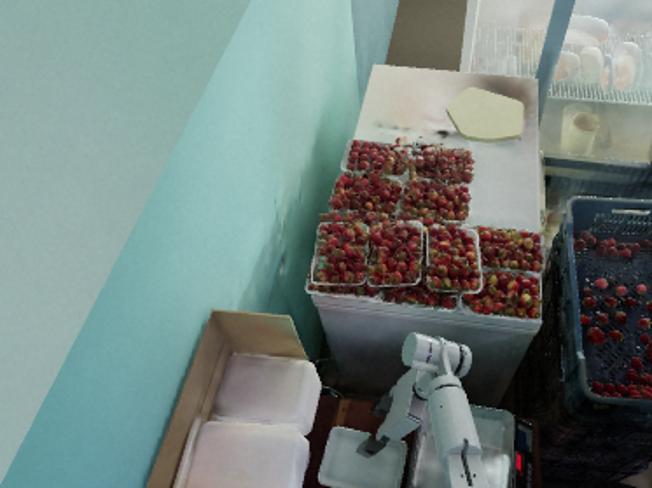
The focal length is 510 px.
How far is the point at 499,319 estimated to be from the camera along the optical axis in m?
1.324

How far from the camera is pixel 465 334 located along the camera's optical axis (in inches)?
57.54

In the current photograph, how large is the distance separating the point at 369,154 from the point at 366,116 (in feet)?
0.831

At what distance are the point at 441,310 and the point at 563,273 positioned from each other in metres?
0.388

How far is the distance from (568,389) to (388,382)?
778 millimetres

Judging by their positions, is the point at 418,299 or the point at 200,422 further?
the point at 418,299

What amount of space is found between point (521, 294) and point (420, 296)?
27.4 centimetres

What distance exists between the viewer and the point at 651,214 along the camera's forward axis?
136.6 cm

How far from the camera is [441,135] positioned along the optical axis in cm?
173.3

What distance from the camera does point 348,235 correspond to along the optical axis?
4.707 ft

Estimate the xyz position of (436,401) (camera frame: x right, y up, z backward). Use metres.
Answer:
(0.200, -0.280, -0.886)

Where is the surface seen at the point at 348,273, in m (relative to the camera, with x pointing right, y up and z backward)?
(0.069, -0.080, -1.359)

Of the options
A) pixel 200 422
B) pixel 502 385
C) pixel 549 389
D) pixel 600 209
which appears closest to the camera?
pixel 200 422

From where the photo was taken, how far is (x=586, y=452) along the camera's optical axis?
1.521 meters

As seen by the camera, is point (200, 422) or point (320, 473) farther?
point (320, 473)

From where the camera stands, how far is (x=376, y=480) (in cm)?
131.8

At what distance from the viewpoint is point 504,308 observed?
1.297m
